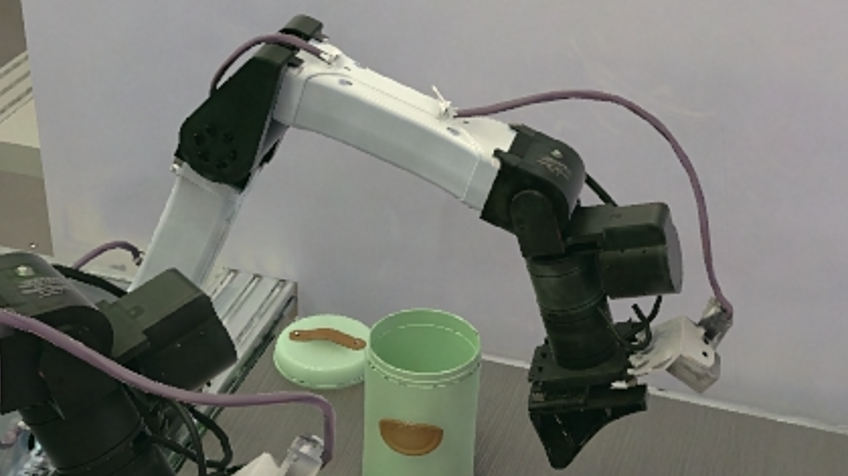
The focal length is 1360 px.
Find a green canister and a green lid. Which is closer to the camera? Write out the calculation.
Green canister: at (426, 426), depth ≈ 121.4 cm
Green lid: at (296, 355), depth ≈ 142.1 cm
Comparison: 121.4 < 142.1
Answer: green canister
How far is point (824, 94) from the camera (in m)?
1.309
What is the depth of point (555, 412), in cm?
112.4
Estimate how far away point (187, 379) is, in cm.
80.9
